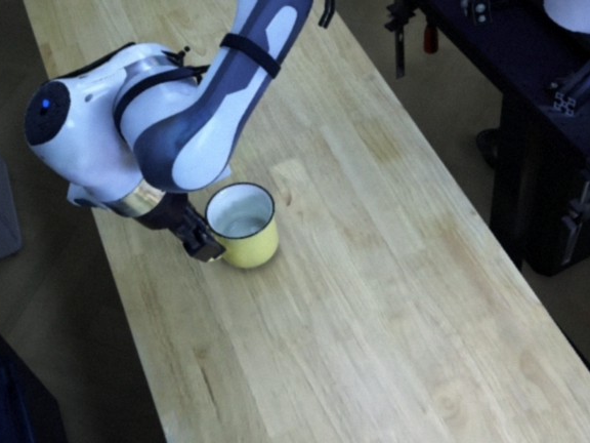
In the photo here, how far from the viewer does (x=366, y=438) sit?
1.01 meters

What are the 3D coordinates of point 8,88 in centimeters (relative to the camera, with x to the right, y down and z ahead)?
(-86.3, -40.0, 249.5)

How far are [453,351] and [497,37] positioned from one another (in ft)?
1.66

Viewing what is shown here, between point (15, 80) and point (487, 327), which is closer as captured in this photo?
point (487, 327)

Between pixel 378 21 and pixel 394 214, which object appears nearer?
pixel 394 214

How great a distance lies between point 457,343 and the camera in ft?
3.52

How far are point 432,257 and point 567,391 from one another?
250 millimetres

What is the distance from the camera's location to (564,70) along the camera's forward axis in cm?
122.0

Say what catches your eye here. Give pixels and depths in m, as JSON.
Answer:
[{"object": "yellow mug", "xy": [254, 239], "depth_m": 1.118}]

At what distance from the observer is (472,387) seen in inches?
40.76

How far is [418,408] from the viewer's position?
102.7cm

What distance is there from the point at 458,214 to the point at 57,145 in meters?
0.59

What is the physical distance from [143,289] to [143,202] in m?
0.26

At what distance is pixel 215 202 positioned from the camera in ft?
3.77

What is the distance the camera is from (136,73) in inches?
33.49

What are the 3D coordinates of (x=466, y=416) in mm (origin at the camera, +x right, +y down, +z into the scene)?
(208, 237, 1014)

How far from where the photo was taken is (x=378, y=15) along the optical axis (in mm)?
2470

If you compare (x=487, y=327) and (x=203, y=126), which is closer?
(x=203, y=126)
